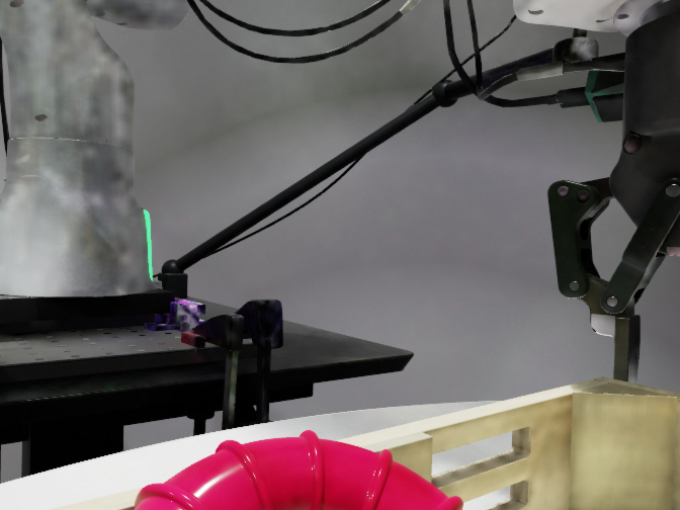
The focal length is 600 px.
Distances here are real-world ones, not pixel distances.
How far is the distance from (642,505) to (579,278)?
10.5 cm

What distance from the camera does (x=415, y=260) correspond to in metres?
1.525

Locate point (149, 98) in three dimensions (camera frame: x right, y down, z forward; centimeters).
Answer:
(-53.6, -43.9, 167.3)

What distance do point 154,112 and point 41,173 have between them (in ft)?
3.985

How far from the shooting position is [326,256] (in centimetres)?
157.3

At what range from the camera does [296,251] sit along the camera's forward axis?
1590mm

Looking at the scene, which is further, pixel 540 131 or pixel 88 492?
pixel 540 131

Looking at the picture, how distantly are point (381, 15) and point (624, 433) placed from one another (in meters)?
1.466

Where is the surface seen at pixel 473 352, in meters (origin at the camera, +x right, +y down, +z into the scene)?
(0.334, 0.245, 1.498)

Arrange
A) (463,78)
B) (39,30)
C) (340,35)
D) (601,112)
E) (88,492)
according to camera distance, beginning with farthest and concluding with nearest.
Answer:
1. (340,35)
2. (39,30)
3. (463,78)
4. (601,112)
5. (88,492)

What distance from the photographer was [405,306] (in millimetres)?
1532

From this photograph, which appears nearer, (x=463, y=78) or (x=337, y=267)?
(x=463, y=78)

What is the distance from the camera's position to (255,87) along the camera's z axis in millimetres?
1607

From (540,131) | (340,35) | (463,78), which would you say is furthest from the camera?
(340,35)

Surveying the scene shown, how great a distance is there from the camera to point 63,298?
53.0 cm

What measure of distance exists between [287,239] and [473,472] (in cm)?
140.4

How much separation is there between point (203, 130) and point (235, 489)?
160.6cm

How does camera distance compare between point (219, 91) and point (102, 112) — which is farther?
point (219, 91)

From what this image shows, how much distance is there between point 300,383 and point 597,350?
112.3 cm

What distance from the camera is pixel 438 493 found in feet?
0.450

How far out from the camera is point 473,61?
1488 mm

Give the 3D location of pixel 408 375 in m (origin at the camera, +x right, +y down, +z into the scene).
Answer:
(0.175, 0.311, 1.533)

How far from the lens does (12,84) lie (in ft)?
1.782
